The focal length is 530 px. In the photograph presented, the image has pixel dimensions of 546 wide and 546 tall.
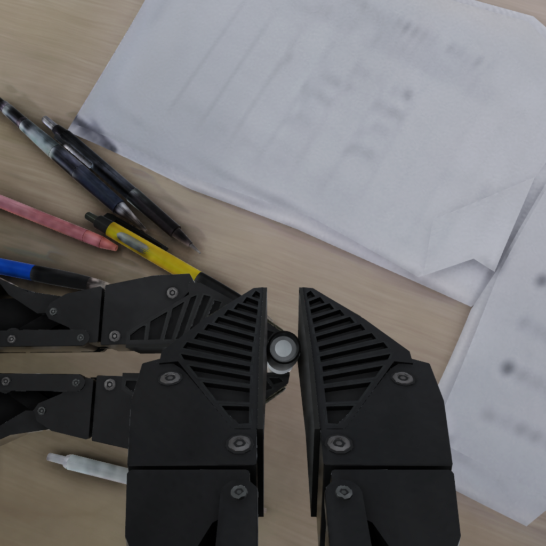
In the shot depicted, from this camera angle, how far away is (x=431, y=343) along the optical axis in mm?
347

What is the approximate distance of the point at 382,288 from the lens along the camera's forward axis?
356mm

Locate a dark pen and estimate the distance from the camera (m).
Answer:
(34, 134), 0.371 m

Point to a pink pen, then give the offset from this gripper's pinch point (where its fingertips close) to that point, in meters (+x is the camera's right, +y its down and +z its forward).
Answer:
(32, 215), offset (-0.167, -0.056, 0.190)

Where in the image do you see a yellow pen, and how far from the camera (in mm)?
[151,251], 350 mm

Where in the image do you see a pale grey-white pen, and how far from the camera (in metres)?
(80, 464), 0.319 metres

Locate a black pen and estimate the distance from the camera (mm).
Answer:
(152,213), 358 mm

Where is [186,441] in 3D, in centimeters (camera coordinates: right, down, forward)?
(-1.7, 3.3, 10.3)

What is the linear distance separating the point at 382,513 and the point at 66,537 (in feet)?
0.968

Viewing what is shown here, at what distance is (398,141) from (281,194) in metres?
0.094

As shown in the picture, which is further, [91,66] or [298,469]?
[91,66]

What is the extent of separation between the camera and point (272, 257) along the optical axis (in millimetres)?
361

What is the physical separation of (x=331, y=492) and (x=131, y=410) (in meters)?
0.046

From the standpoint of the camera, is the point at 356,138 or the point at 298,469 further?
the point at 356,138

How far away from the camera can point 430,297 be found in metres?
0.355

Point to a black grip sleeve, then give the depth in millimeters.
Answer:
(276, 363), 154 millimeters

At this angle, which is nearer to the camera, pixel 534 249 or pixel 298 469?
pixel 298 469

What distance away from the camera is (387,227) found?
1.194 feet

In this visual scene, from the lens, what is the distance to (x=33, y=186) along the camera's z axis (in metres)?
0.373

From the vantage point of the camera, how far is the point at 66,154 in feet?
1.205

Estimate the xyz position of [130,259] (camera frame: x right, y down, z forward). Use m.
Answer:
(-0.097, -0.009, 0.360)

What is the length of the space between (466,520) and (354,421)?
0.865 feet

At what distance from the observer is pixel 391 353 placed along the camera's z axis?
13.1 cm
